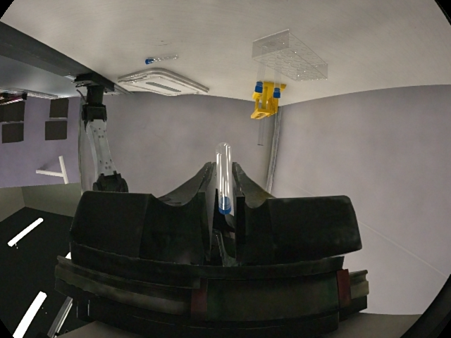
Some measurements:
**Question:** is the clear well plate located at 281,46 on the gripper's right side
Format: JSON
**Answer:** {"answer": true}

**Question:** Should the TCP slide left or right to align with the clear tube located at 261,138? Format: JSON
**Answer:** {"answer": "right"}

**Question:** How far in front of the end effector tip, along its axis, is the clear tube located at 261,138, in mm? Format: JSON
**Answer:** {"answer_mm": 276}

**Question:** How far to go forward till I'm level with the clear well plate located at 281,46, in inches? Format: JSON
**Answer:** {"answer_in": 7.0}

